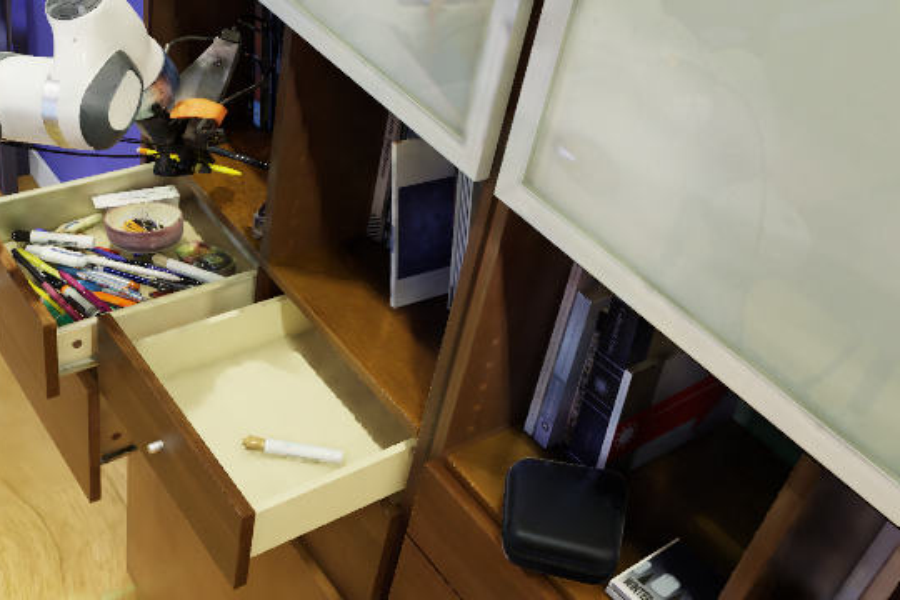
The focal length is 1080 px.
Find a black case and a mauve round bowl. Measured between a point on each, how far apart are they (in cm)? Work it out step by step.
Black case: pixel (580, 512), depth ~ 109.3 cm
Mauve round bowl: pixel (112, 225), depth ~ 157.9 cm
Offset across the image ~ 66.8 cm
Depth offset = 157.9 - 109.3 = 48.6 cm
Distance = sqrt(offset across the image**2 + depth offset**2) = sqrt(66.8**2 + 48.6**2) = 82.6 cm
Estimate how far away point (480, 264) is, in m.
1.042
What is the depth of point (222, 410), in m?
1.364
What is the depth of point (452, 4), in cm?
95.5
